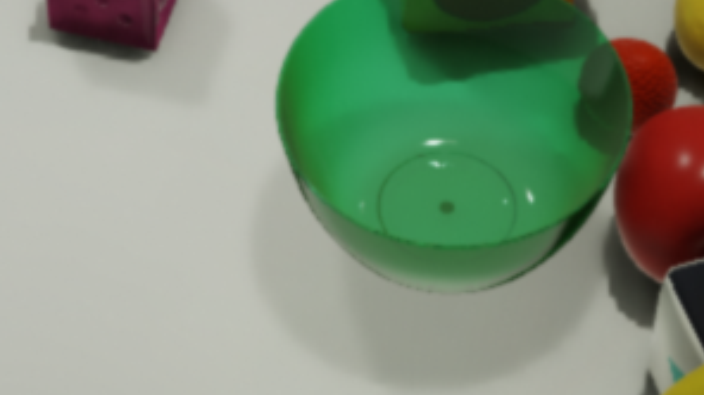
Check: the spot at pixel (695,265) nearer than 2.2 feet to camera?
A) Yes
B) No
B
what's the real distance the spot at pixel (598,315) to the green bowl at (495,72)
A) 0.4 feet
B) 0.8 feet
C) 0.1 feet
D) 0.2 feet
A
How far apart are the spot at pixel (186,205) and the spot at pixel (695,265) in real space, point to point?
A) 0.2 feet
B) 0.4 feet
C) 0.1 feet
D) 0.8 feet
D
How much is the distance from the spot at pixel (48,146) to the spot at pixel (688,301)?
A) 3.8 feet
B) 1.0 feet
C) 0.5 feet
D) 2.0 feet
B
